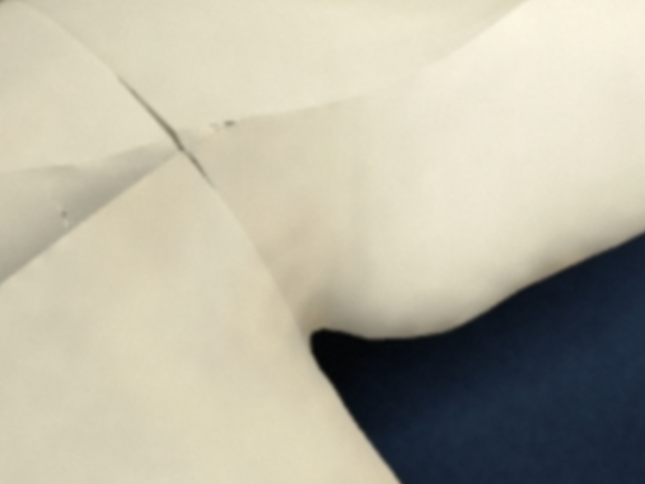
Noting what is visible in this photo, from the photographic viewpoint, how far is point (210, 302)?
4.95 inches

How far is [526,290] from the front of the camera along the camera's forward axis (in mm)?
192

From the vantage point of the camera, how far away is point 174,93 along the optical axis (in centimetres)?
13.3

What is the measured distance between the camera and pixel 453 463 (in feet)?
0.613

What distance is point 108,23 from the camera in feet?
0.466

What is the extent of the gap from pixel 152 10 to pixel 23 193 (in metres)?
0.030

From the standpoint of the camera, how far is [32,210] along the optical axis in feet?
0.409

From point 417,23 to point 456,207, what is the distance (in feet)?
0.066

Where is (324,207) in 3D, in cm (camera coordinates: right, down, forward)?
(0.0, -0.3, 13.9)

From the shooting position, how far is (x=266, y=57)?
0.467 feet

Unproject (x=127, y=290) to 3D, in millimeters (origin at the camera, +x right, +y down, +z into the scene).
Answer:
(-16, 4, 120)

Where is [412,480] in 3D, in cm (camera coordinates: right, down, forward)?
(1.1, 3.0, 18.5)

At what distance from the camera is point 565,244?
154 millimetres

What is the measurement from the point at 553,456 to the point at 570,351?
14 mm

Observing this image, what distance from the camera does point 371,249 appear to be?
0.477 ft
